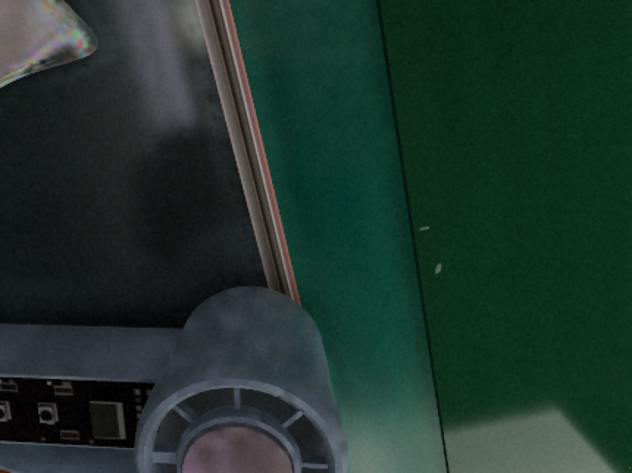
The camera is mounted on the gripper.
<question>Quick check: how far is the handheld fan at 227,382 from the point at 66,31 in inches? Leave out the unit.</question>
<answer>4.4</answer>
<question>How much greater is the camera distance to the point at 479,121 than to the handheld fan at 227,382 in inches? Leave out the unit.</question>
<answer>2.1</answer>
<question>Estimate depth: the point at 300,328. Give it in inches. Leave out the unit.</question>
<answer>6.3</answer>
